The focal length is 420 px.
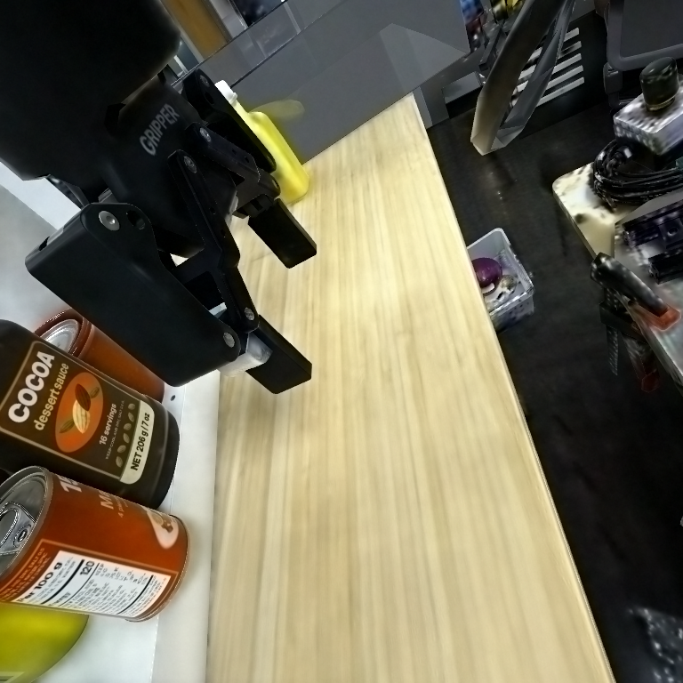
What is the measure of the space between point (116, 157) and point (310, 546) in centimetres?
21.4

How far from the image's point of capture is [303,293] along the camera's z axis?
383 mm

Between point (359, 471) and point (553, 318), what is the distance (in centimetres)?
134.8

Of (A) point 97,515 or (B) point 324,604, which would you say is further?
(B) point 324,604

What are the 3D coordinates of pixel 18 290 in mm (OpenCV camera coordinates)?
(-229, -36, 296)

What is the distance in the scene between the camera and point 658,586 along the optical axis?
2.996ft

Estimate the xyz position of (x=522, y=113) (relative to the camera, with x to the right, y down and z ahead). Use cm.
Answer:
(4.7, -6.0, 11.0)

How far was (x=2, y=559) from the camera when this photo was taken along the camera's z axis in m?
0.17

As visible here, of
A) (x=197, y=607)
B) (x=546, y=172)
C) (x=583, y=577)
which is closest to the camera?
(x=197, y=607)

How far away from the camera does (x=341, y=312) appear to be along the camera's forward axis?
1.127ft

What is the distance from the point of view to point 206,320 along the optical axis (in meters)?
0.13

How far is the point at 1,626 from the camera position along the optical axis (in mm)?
203

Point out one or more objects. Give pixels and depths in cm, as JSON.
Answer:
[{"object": "red can", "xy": [62, 535], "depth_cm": 17.5}]

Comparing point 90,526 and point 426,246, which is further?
point 426,246

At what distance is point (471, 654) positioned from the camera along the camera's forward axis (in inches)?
7.01

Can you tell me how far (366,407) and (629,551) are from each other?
1.05m

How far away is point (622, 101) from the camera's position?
1.28m

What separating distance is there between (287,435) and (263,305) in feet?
0.50
